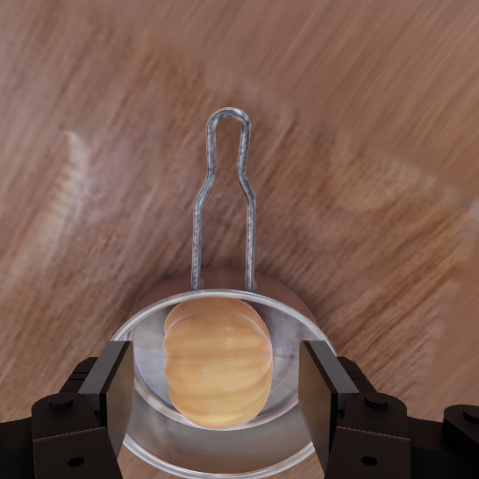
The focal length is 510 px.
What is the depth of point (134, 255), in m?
0.214
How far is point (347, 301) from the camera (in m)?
0.221
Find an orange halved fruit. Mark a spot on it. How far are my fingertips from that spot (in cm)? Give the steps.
Where the fingertips would meet: at (216, 376), depth ~ 15.0 cm
Orange halved fruit: at (214, 365), depth ~ 19.9 cm
Forward = object depth - fingertip depth = 19.9 - 15.0 = 4.9 cm
Right of the fingertips ~ 0.0 cm
Down from the fingertips ~ 0.9 cm
Straight-line distance = sqrt(forward**2 + right**2 + down**2) = sqrt(4.9**2 + 0.0**2 + 0.9**2) = 5.0 cm
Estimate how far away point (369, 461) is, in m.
0.081
